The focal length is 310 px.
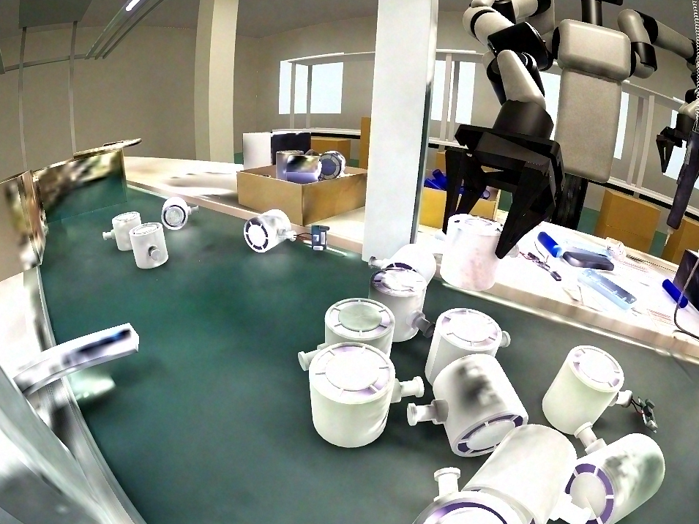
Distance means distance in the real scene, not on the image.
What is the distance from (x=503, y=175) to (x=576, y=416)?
8.82 inches

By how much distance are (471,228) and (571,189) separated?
2.449 feet

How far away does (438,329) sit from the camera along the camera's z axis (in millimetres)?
218

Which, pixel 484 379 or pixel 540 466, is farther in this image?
pixel 484 379

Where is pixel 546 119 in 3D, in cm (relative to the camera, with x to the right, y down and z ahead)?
(17.9, -13.0, 22.1)

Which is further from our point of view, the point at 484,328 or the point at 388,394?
the point at 484,328

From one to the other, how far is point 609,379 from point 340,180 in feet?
1.601

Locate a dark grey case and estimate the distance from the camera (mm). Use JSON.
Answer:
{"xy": [577, 257], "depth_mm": 406}

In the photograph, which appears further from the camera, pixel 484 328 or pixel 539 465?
pixel 484 328

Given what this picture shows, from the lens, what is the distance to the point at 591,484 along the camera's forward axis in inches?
4.09

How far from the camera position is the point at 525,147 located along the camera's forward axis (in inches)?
8.37

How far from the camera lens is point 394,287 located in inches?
10.53

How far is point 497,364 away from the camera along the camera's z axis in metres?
0.188

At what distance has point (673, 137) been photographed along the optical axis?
368 mm

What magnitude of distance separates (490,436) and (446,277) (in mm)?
142

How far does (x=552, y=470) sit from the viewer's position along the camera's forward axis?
10.8 centimetres

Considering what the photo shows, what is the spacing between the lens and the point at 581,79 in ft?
1.669

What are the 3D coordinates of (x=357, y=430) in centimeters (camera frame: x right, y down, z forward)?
(0.4, 10.4, 17.0)
